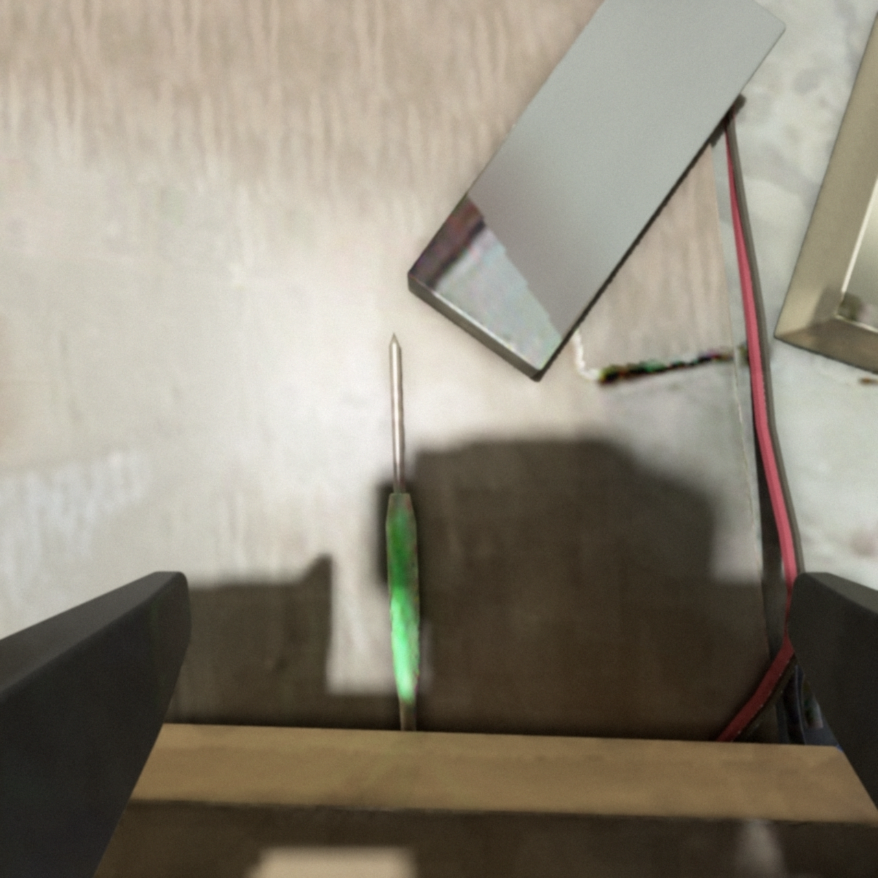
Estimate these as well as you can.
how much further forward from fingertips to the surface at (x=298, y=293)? 4.5 inches
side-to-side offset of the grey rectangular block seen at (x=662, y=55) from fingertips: 2.0 inches right
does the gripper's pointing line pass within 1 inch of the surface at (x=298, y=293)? no
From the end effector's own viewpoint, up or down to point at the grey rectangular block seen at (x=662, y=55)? up
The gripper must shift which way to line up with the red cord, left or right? right
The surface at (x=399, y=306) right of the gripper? no
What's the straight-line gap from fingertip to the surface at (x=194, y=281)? 5.5 inches
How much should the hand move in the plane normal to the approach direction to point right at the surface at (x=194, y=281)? 2.9 inches left / 1.4 inches up
